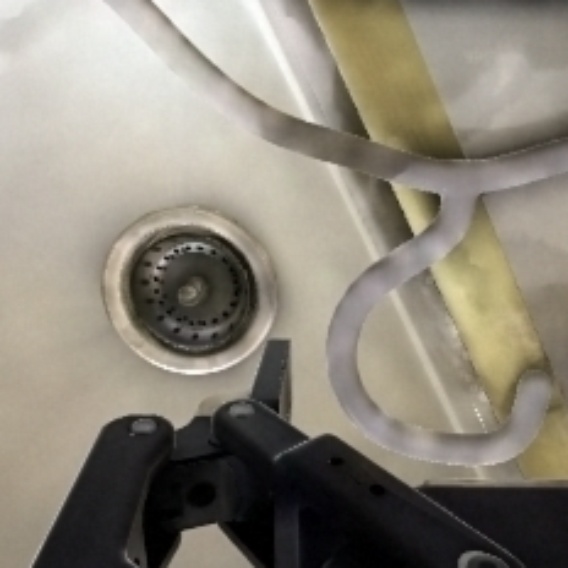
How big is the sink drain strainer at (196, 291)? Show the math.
Physical size: about 8.0 cm
Endpoints: (129, 291), (251, 291)
Size in pixels = 251 - 129 = 122 px
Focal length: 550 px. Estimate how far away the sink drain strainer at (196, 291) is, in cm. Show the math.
Depth = focal length * physical size / size in pixels = 550 * 8.0 / 122 = 36.1 cm
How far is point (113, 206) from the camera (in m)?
0.340
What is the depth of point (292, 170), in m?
0.324
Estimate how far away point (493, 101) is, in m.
0.149
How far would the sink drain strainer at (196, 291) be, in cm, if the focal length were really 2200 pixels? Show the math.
Depth = focal length * physical size / size in pixels = 2200 * 8.0 / 122 = 144.3 cm
